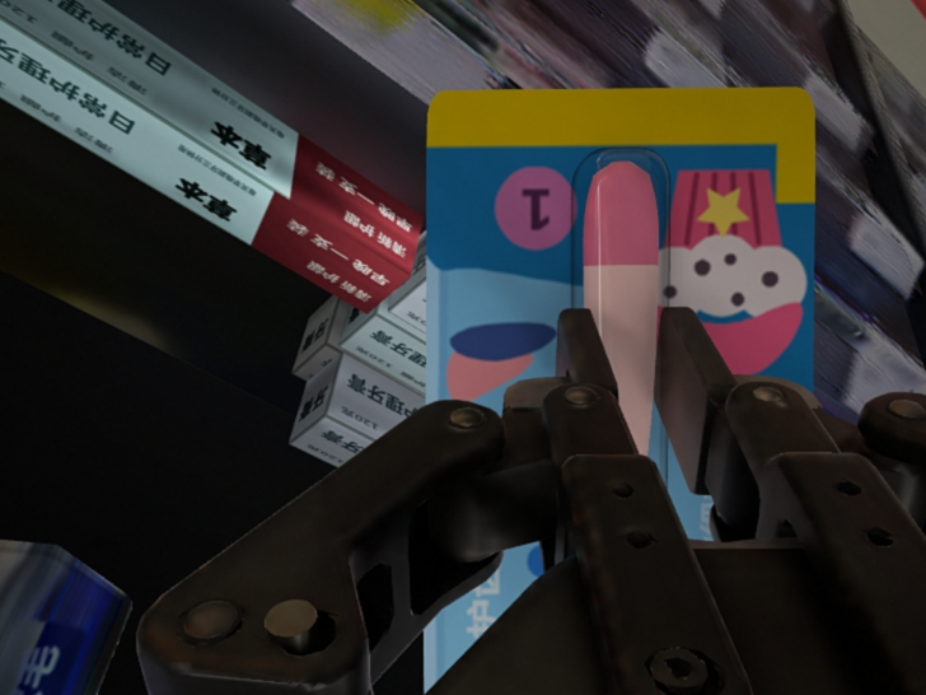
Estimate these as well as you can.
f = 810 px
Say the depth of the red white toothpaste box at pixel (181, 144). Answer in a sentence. From the lens, the red white toothpaste box at pixel (181, 144) is about 36.4 centimetres away.
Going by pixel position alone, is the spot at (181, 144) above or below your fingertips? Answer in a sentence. The spot at (181, 144) appears above the fingertips in the photo.
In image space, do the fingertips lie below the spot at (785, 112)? Yes.
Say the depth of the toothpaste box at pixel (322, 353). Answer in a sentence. From the lens, the toothpaste box at pixel (322, 353) is about 46.8 centimetres away.
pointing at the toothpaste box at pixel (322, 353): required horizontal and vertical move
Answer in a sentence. The gripper is lined up with the toothpaste box at pixel (322, 353) once it moves 11.9 centimetres to the left and 13.0 centimetres down.
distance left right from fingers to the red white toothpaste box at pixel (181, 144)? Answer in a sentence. Compared with the fingertips, the red white toothpaste box at pixel (181, 144) sits off to the side by 16.2 centimetres to the left.
